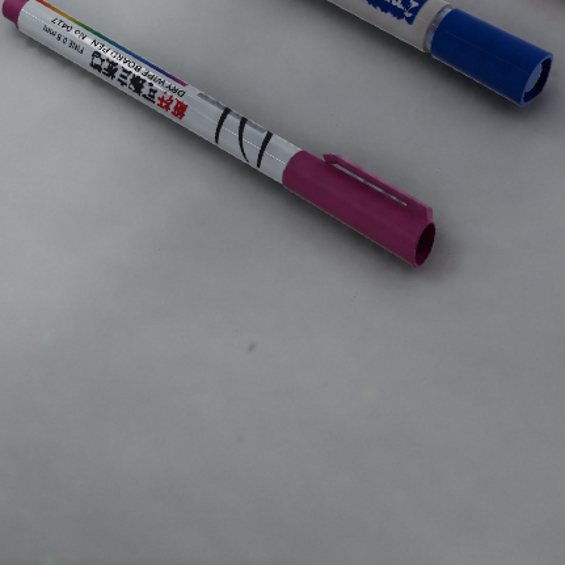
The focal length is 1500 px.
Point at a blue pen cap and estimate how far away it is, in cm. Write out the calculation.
Location: (517, 79)
Edge pixels: (436, 29), (545, 84)
Size in pixels = √((545 - 436)² + (84 - 29)²) = 122 px
True size ≈ 3.4 cm
Distance from the camera = focal length · true size / size in pixels = 1500 · 3.4 / 122 = 41.8 cm
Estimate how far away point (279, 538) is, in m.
0.329
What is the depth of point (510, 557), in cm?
32.6
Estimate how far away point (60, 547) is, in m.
0.327
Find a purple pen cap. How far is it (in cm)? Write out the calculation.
Location: (414, 223)
Edge pixels: (292, 158), (433, 243)
Size in pixels = √((433 - 292)² + (243 - 158)²) = 165 px
True size ≈ 4.2 cm
Distance from the camera = focal length · true size / size in pixels = 1500 · 4.2 / 165 = 38.2 cm
